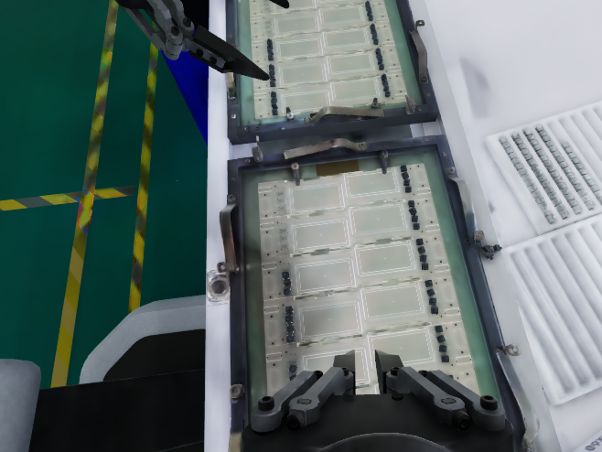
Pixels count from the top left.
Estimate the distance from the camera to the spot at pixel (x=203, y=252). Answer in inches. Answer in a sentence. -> The z-distance from the camera to the spot at pixel (x=203, y=252) is 45.7 in.
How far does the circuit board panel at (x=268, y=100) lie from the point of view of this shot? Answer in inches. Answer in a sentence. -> The image puts the circuit board panel at (x=268, y=100) at a depth of 16.1 in.
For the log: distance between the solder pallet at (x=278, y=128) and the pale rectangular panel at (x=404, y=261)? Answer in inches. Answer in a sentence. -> The direct distance between the solder pallet at (x=278, y=128) and the pale rectangular panel at (x=404, y=261) works out to 8.2 in.
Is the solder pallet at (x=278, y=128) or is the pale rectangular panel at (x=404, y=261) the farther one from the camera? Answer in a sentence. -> Of the two, the solder pallet at (x=278, y=128) and the pale rectangular panel at (x=404, y=261), the farther is the solder pallet.
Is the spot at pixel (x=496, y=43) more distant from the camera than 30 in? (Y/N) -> N
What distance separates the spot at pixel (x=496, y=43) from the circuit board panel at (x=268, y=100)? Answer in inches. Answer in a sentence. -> The vector from the spot at pixel (x=496, y=43) to the circuit board panel at (x=268, y=100) has a length of 14.6 in.
